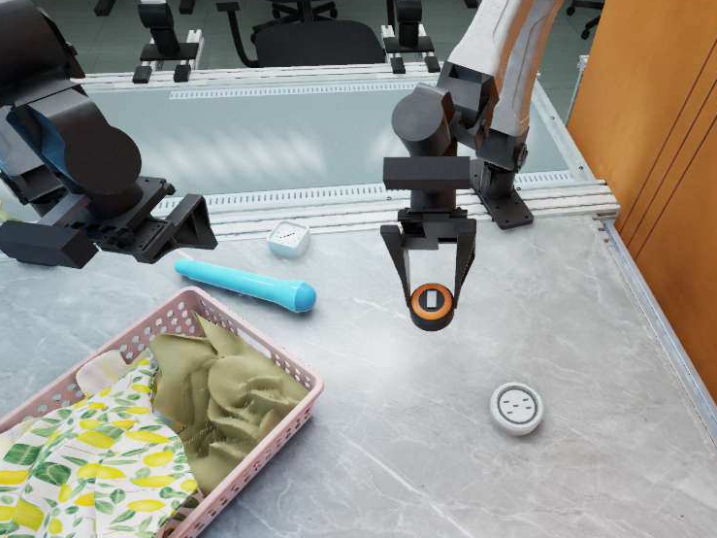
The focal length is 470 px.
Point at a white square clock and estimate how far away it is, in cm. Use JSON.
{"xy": [279, 238], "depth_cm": 78.9}
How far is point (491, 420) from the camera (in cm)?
63.7
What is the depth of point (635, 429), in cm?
63.9
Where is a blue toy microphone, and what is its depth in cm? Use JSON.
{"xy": [292, 290], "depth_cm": 69.1}
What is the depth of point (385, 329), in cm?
71.6
